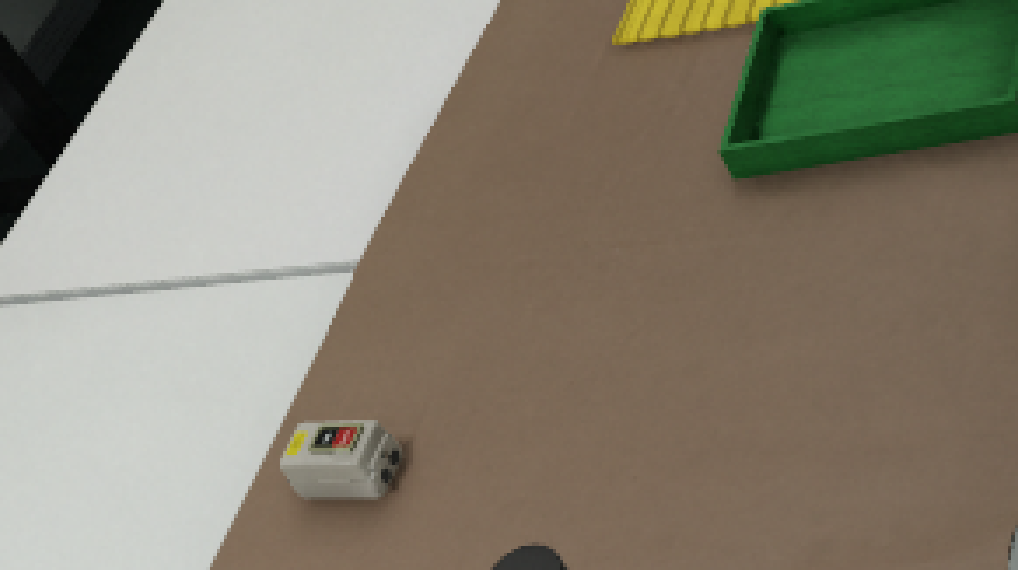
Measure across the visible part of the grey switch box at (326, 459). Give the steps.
Actual size ≈ 11.7 cm
Opposite edges: (280, 461), (401, 456)
Size in pixels = √((401 - 280)² + (461 - 456)²) = 121 px
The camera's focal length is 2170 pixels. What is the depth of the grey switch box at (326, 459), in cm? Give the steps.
Depth = focal length · actual size / size in pixels = 2170 · 11.7 / 121 = 209.8 cm
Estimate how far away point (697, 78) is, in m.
2.282
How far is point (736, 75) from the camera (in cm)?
225.2
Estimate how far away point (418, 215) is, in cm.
234.7
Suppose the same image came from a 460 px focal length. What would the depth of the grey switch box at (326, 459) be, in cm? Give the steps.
Depth = focal length · actual size / size in pixels = 460 · 11.7 / 121 = 44.5 cm
